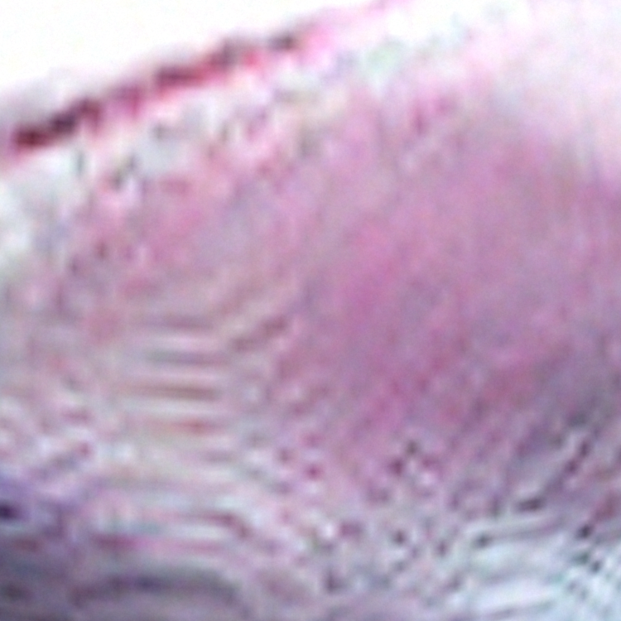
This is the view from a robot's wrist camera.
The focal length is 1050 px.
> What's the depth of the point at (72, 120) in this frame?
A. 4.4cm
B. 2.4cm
A
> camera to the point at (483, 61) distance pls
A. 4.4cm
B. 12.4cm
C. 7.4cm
A
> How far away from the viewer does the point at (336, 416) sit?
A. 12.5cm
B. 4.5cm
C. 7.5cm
B
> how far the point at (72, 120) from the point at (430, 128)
1.5cm
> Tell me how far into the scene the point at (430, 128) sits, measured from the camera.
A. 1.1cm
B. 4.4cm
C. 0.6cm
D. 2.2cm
B
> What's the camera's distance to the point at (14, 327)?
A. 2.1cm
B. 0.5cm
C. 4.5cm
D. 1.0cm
C
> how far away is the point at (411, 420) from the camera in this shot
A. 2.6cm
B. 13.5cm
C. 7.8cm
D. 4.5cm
D
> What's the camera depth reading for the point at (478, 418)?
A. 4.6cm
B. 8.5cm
A
